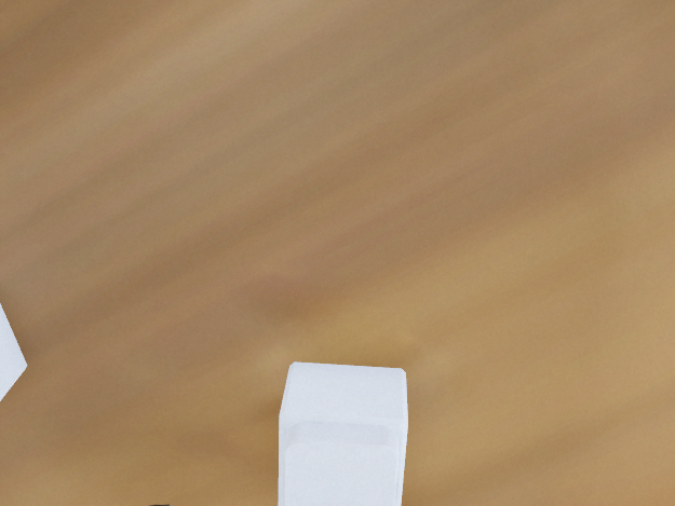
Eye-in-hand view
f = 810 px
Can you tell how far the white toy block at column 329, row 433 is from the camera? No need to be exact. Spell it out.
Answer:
Five inches
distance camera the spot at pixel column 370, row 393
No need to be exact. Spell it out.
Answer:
Five inches
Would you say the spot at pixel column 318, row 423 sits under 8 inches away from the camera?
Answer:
Yes
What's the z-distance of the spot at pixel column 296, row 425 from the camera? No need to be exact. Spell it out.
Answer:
Five inches
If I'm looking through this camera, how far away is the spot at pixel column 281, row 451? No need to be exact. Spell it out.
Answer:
Five inches
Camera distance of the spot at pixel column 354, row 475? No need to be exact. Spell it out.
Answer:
Five inches
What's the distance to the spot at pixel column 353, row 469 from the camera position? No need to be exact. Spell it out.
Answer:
Five inches
